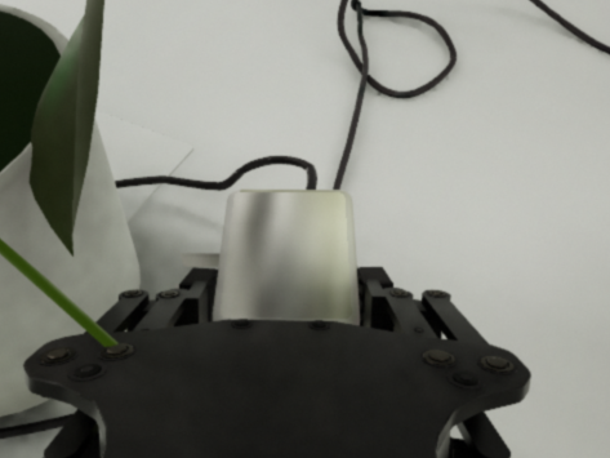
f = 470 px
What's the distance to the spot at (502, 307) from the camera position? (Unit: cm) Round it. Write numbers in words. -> twenty-four centimetres
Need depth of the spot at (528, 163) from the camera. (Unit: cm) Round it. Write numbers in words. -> thirty-one centimetres
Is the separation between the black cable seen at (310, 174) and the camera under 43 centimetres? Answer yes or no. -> yes
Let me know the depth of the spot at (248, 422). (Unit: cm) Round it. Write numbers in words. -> seven centimetres
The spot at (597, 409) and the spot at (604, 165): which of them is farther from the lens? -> the spot at (604, 165)
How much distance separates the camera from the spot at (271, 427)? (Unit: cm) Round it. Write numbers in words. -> seven centimetres
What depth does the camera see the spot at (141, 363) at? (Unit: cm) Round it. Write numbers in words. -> eight centimetres
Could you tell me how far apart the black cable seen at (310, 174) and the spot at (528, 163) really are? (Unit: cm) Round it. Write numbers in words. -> seventeen centimetres
